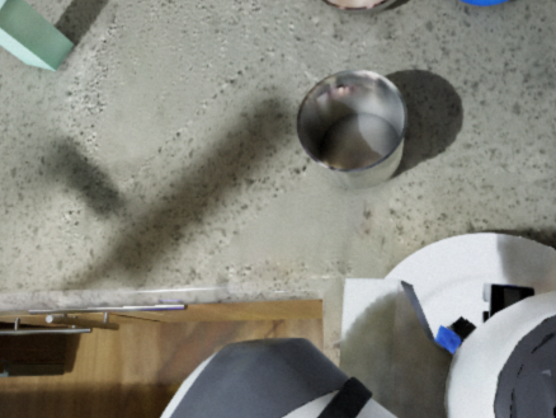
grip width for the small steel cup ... 0.104 m
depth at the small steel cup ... 0.591 m
